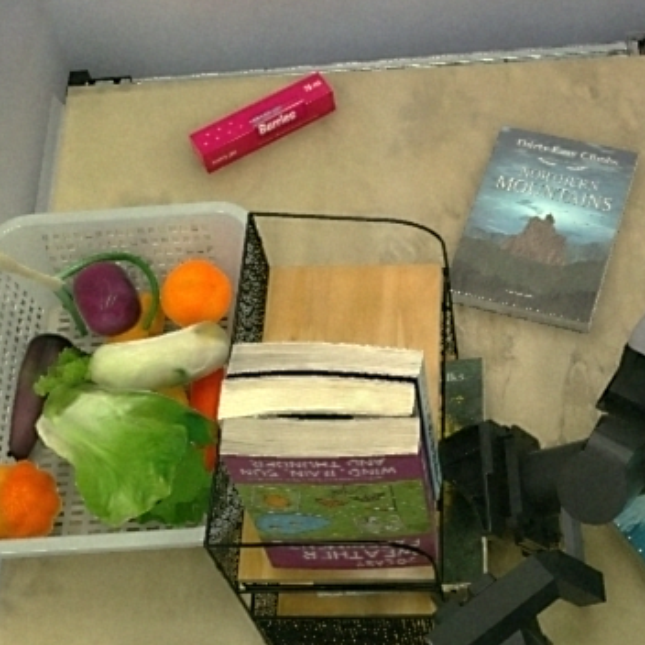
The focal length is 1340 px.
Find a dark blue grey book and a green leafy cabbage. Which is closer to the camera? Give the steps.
Dark blue grey book: pixel (570, 198), depth ~ 137.4 cm
Green leafy cabbage: pixel (116, 473), depth ~ 114.5 cm
Compare the depths: 114.5 < 137.4
Closer: green leafy cabbage
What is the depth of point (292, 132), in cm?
147.3
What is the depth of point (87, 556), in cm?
121.8
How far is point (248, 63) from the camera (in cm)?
158.4
